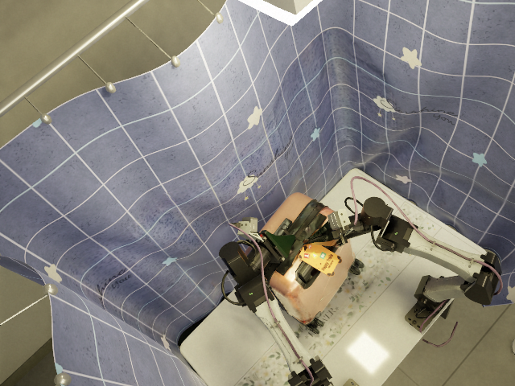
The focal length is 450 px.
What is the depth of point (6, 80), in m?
1.624
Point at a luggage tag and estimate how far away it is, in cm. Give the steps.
Pixel: (327, 256)
Edge pixels: (301, 246), (335, 267)
Size in the image = √((335 - 301)² + (267 - 246)²) = 40 px
Physical size ≈ 10.8 cm
Distance = focal length · physical size / size in the image = 450 · 10.8 / 40 = 121.5 cm
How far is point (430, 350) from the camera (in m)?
2.112
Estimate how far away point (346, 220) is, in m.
1.118
